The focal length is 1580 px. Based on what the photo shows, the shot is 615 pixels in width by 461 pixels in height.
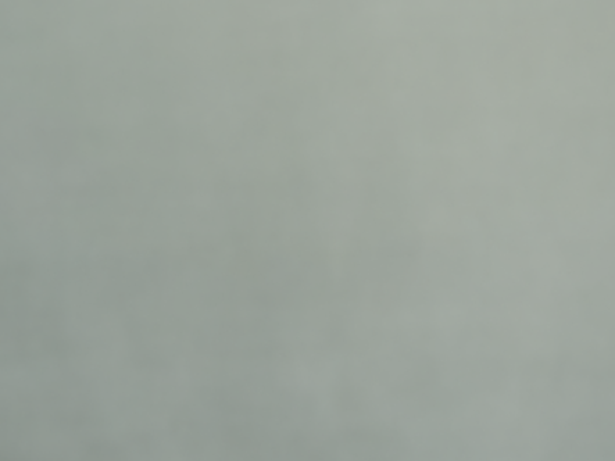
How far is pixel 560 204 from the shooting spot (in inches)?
5.75

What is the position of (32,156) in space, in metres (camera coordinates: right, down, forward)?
(-0.026, -0.007, 0.150)

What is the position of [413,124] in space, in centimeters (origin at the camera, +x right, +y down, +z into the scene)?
(1.0, -1.0, 14.7)

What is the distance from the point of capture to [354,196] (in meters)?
0.147

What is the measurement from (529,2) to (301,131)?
0.024m

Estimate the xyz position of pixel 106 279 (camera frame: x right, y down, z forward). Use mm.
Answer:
(-19, 5, 149)

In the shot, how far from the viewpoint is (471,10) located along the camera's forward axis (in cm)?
14.7

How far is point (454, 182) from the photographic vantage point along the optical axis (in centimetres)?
14.7

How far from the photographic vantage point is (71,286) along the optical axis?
14.9 cm

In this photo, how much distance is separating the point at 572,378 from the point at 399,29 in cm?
3.6

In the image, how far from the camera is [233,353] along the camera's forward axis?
0.148 meters

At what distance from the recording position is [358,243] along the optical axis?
14.7 cm

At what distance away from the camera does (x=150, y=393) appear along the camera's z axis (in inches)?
5.84

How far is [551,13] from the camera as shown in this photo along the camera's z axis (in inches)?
5.77
